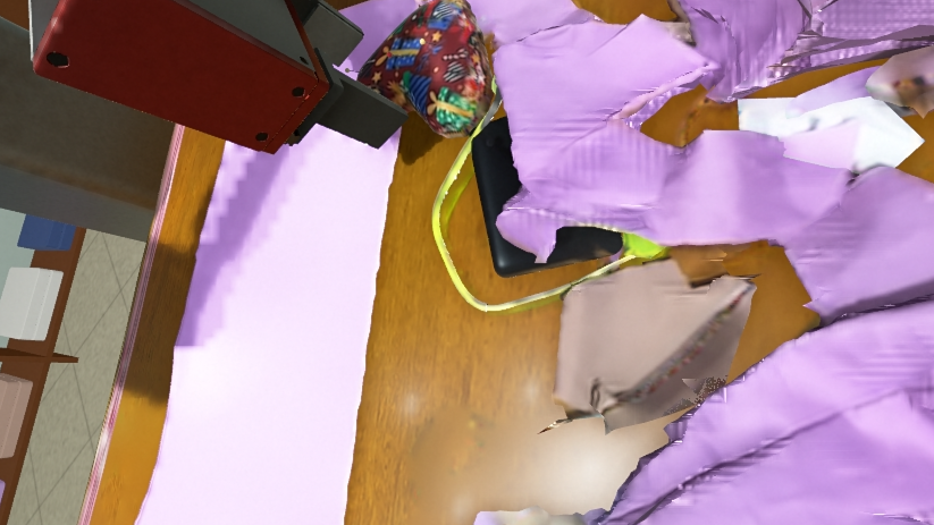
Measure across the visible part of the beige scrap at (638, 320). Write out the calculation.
Actual span ≈ 6.6 cm
Endpoints: (621, 268), (670, 414)
Span in pixels = √((670 - 621)² + (414 - 268)²) = 154 px
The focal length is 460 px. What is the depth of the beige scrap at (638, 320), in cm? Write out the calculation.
Distance = focal length × actual span / span in pixels = 460 × 6.6 / 154 = 19.7 cm
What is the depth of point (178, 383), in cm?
33.7
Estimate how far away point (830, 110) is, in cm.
19.0
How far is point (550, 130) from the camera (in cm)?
21.1
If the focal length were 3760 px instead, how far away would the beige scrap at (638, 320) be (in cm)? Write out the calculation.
Distance = focal length × actual span / span in pixels = 3760 × 6.6 / 154 = 161.1 cm
